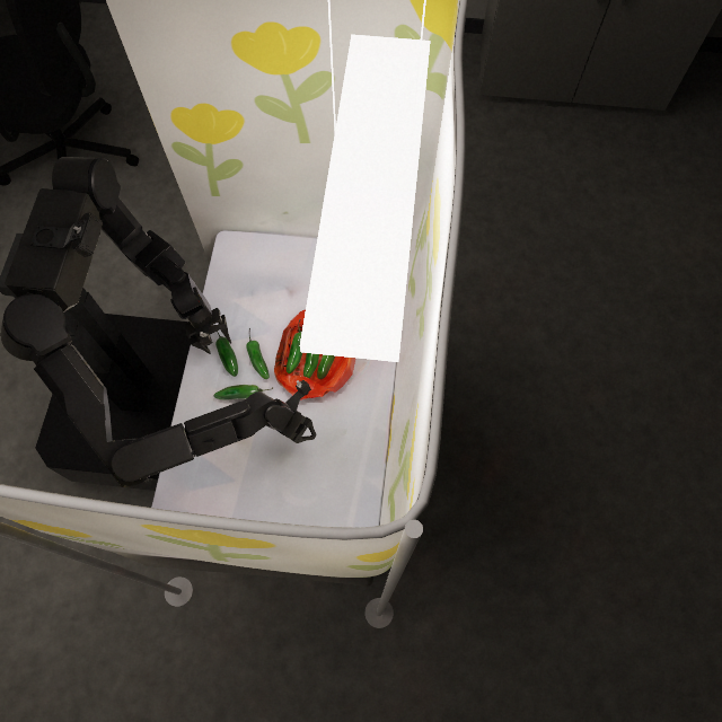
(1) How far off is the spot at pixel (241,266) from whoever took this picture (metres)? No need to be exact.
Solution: 2.1 m
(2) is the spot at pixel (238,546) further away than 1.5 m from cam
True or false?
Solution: false
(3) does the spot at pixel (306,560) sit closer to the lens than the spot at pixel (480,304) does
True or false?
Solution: true
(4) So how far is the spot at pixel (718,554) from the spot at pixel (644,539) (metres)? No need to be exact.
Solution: 0.3 m
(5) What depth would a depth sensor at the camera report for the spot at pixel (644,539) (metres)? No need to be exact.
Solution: 2.4 m
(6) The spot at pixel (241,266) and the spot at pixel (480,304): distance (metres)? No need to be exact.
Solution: 1.2 m
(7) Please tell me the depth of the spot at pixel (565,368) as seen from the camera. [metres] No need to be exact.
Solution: 2.7 m
